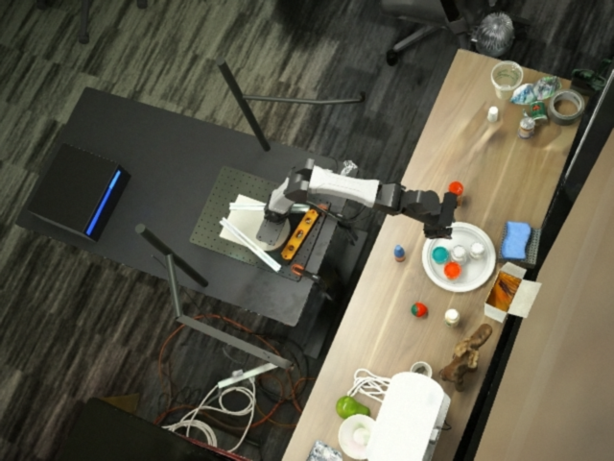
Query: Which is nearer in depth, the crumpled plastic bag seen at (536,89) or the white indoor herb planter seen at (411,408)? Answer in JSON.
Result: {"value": "white indoor herb planter"}
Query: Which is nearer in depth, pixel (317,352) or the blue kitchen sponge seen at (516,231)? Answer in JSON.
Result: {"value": "blue kitchen sponge seen at (516,231)"}
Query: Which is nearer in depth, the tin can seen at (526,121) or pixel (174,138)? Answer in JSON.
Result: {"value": "tin can seen at (526,121)"}
